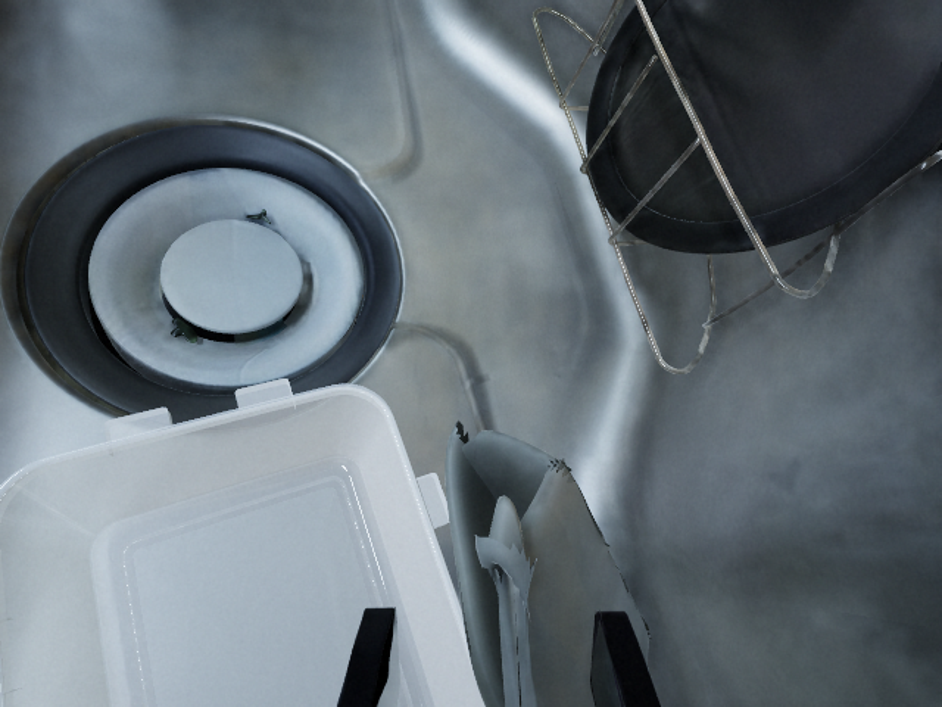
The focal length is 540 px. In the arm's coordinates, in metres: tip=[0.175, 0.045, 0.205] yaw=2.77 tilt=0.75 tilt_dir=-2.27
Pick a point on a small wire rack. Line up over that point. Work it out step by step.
Small wire rack: pixel (744, 221)
Where the gripper would land: (397, 612)
Gap right in the picture: about 0.098 m
Gap up in the picture: about 0.134 m
Picture right, in the arm's axes = (cos(yaw), sin(yaw)) = (cos(2.77), sin(2.77)) = (-0.932, 0.363)
Picture up, in the arm's axes = (-sin(yaw), cos(yaw)) = (-0.363, -0.932)
Move = gap right * picture right + gap up * picture up = 0.098 * (-0.932, 0.363) + 0.134 * (-0.363, -0.932) = (-0.140, -0.089) m
Target = tip + move = (0.175, 0.045) + (-0.140, -0.089) = (0.035, -0.044) m
Distance to move = sqrt((-0.140)^2 + (-0.089)^2) = 0.166 m
Lined up before moving (within 0.02 m)? 0.166 >= 0.02, so no
